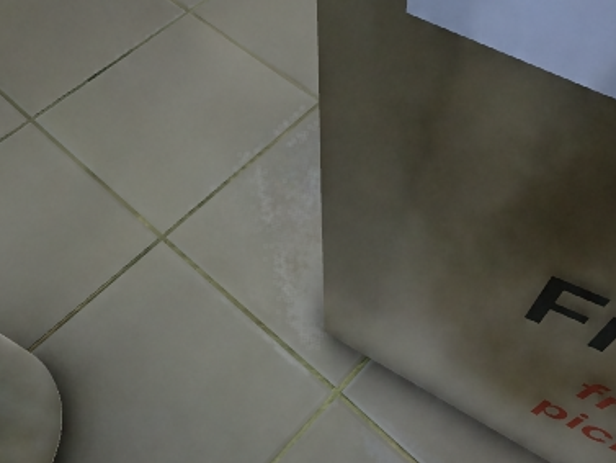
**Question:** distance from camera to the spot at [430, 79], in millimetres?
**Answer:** 110 millimetres

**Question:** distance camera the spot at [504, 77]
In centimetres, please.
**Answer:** 9.8 centimetres

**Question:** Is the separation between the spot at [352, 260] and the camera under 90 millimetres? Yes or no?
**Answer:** no

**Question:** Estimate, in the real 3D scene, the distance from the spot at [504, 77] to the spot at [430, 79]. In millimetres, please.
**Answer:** 16 millimetres

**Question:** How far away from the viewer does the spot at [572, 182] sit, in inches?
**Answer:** 4.1 inches

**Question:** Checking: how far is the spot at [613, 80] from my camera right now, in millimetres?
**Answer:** 83 millimetres

